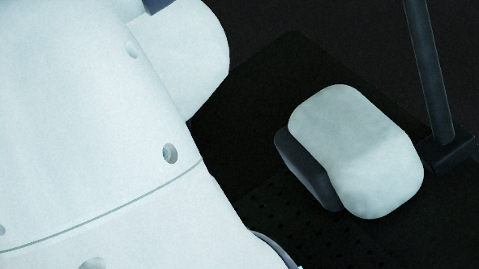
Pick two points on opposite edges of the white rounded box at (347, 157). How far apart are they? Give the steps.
Real span ≈ 11.8 cm
Endpoints: (310, 191), (390, 119)
Span in pixels = sqrt((390 - 310)^2 + (191 - 119)^2) = 108 px
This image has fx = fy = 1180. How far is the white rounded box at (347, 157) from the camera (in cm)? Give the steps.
Depth = focal length * real span / span in pixels = 1180 * 11.8 / 108 = 128.9 cm
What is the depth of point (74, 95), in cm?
51.5
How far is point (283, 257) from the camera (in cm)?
62.0
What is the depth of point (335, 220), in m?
1.32
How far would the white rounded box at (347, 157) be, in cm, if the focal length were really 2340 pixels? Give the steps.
Depth = focal length * real span / span in pixels = 2340 * 11.8 / 108 = 255.7 cm
